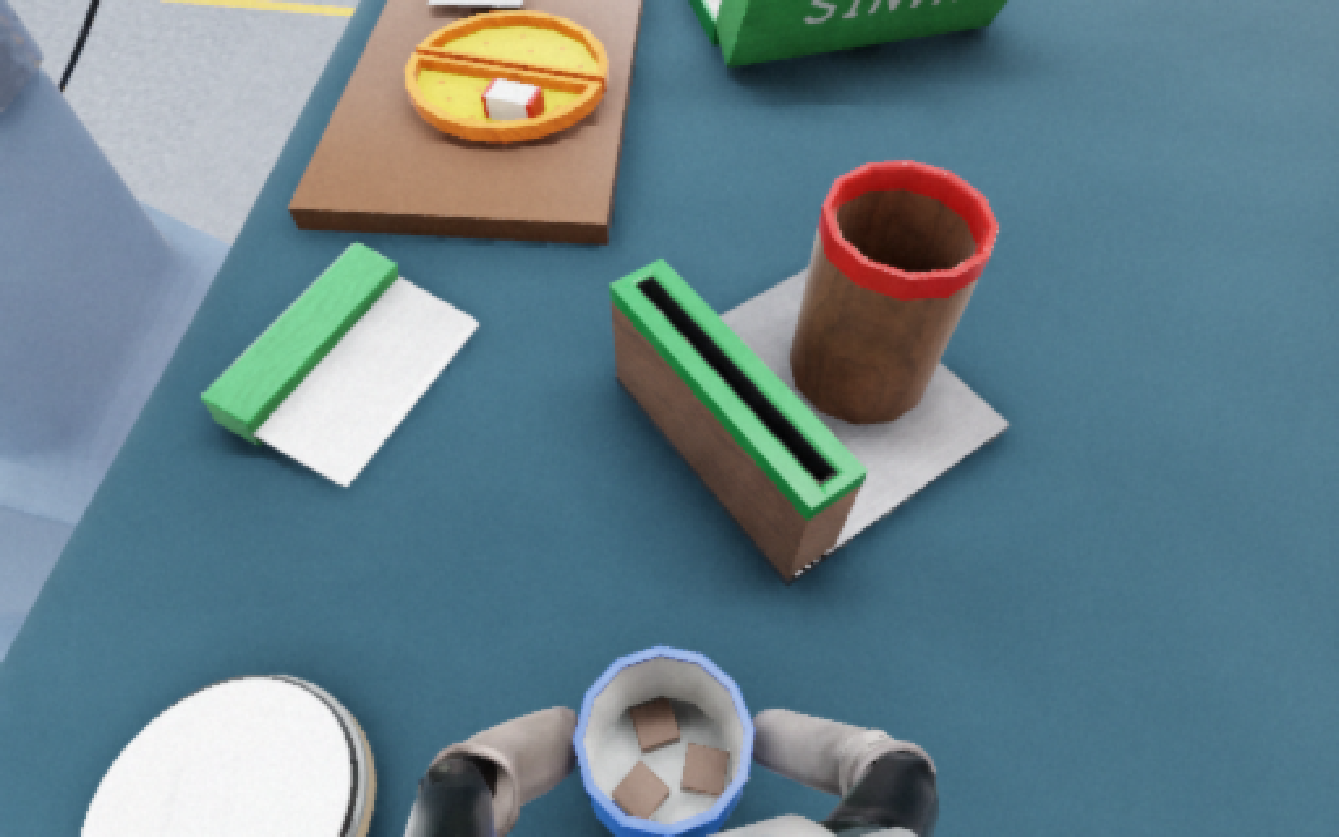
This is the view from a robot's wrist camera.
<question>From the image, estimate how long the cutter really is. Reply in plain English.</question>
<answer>0.096 metres, roughly.</answer>
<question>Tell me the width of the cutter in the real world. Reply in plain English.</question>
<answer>Best guess: 0.066 metres.</answer>
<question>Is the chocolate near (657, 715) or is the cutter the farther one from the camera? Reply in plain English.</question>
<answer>That would be the cutter.</answer>
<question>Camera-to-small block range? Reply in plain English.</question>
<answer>I'd estimate 0.400 metres.</answer>
